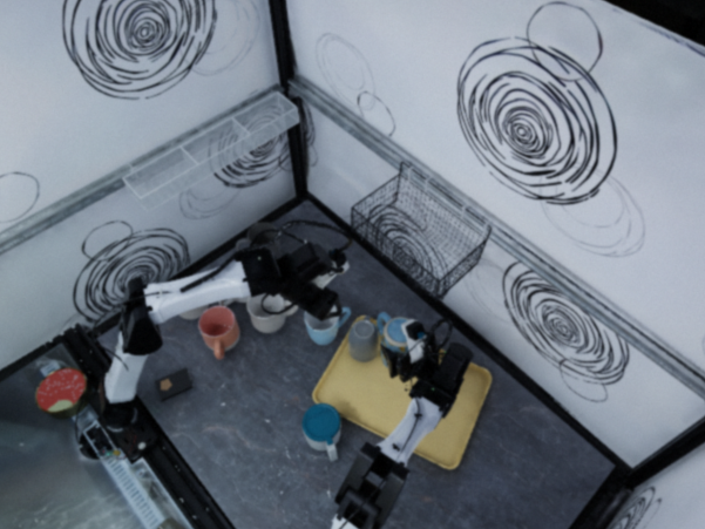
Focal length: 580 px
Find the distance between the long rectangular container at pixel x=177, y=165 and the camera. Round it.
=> Maybe 1.4 m.
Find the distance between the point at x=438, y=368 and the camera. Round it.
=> Maybe 1.3 m.
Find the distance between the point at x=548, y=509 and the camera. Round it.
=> Maybe 1.3 m.
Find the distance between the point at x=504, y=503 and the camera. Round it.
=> Maybe 1.3 m.
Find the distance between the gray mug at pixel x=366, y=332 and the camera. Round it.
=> Maybe 1.4 m.
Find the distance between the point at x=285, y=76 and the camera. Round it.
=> Maybe 1.5 m.
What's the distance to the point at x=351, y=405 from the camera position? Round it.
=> Roughly 1.4 m.
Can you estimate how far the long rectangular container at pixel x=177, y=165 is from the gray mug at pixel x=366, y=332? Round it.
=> That's roughly 0.6 m.
